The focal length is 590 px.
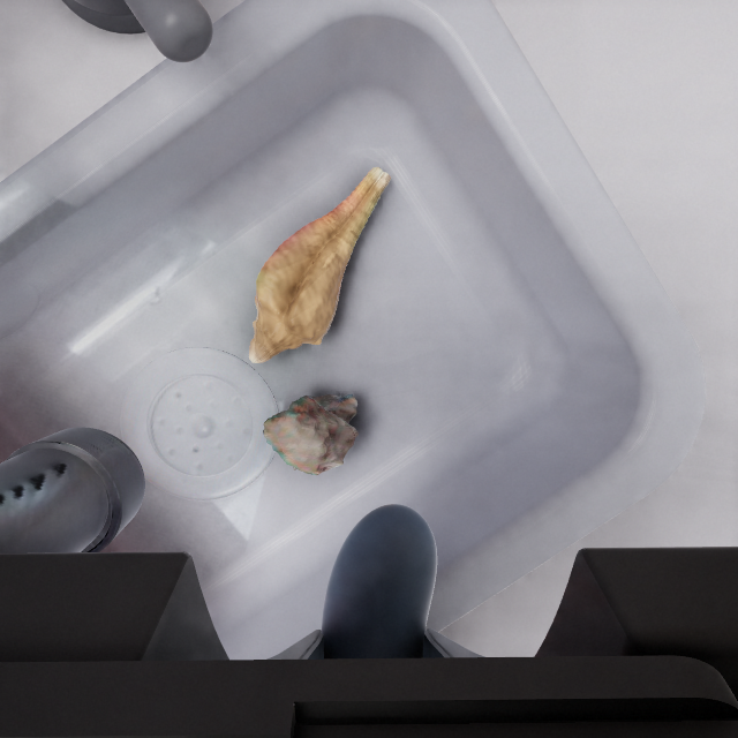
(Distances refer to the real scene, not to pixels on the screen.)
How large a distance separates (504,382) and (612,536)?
7.4 centimetres

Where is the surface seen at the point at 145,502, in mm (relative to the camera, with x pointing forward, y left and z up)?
(241, 91, -54)

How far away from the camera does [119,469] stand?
4.42 inches

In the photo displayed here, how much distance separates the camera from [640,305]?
171 millimetres

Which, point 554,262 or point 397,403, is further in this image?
point 397,403

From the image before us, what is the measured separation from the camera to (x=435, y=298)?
23.3cm

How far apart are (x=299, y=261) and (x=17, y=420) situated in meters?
0.13

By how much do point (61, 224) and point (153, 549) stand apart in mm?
139

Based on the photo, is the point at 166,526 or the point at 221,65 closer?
the point at 221,65

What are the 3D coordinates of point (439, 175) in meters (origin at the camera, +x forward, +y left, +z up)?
(0.219, -0.026, 0.071)

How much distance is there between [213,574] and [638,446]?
172 mm

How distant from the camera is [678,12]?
163 mm

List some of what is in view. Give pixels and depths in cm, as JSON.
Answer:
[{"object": "brown seashell", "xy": [306, 300], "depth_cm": 20.4}, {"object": "grey brown rock", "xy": [318, 432], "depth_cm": 21.2}]

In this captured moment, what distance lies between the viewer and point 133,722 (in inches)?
1.39

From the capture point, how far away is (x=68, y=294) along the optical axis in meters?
0.22

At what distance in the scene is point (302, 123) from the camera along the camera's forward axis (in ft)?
0.69

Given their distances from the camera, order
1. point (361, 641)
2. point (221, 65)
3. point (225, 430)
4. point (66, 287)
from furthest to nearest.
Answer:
1. point (225, 430)
2. point (66, 287)
3. point (221, 65)
4. point (361, 641)

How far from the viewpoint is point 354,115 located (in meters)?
0.22
